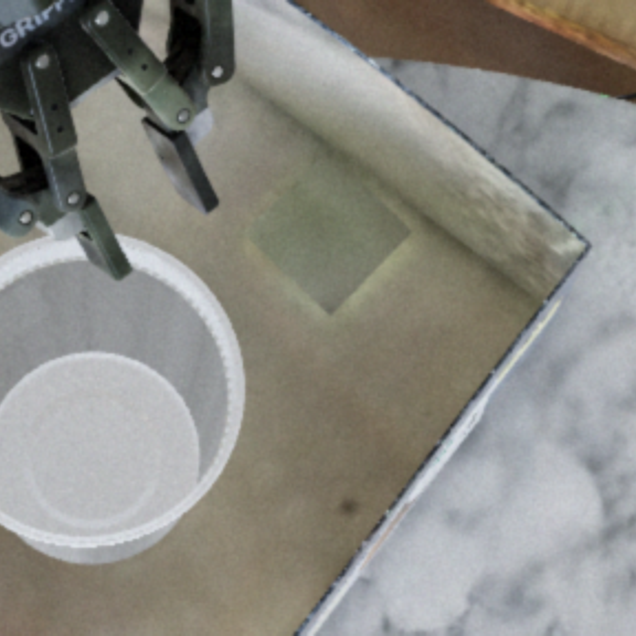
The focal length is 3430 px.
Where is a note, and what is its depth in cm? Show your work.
Position in the image: (336, 239)
Edges: (287, 191), (370, 274)
Span in pixels = sqrt((370 - 287)^2 + (274 - 191)^2) = 117 px
True span: about 4.8 cm
Distance = focal length * true span / span in pixels = 3430 * 4.8 / 117 = 140.7 cm
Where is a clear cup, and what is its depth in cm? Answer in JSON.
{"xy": [43, 444], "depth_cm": 137.2}
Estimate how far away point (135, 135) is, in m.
1.41
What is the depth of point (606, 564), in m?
1.37
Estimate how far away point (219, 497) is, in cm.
137.1
